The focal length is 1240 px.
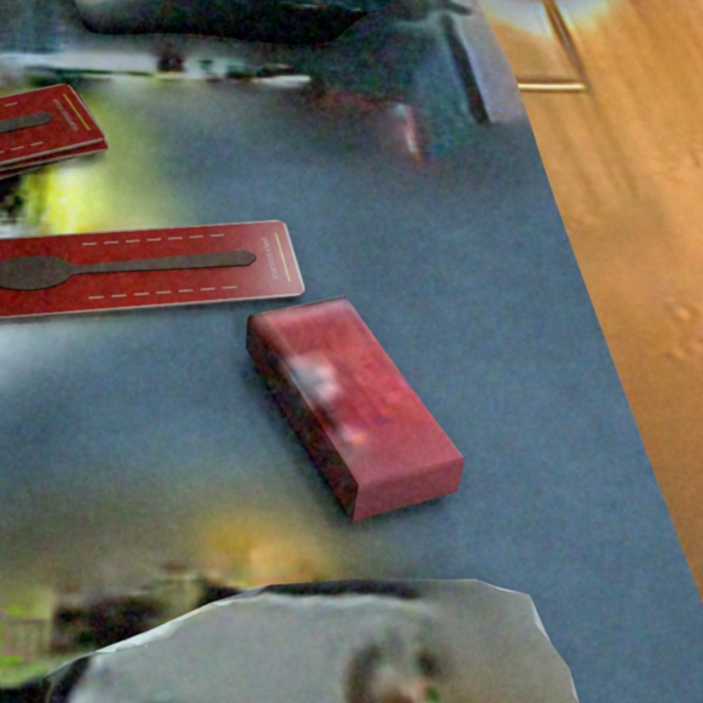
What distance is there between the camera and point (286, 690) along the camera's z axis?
0.302 meters

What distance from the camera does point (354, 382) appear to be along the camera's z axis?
1.301ft

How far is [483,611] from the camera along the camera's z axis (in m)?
0.323

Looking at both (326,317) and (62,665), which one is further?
(326,317)

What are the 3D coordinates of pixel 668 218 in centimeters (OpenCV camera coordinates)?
(20.7, -8.7, 81.5)

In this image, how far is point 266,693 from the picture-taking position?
0.989 feet

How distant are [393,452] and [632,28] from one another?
709mm

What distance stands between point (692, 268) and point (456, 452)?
1.467 ft

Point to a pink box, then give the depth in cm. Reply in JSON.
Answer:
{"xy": [369, 428], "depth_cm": 38.3}

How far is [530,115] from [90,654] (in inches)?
25.19

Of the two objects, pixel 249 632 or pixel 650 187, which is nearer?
pixel 249 632

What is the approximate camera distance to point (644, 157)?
86.3 cm

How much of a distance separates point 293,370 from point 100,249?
0.350 feet

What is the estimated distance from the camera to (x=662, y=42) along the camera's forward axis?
3.215ft

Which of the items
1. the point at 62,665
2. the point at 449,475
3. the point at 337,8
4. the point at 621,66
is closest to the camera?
the point at 62,665

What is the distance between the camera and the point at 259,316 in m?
0.414

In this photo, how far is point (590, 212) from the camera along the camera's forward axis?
0.811 meters

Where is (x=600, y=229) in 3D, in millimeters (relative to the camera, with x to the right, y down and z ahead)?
(159, -78, 799)
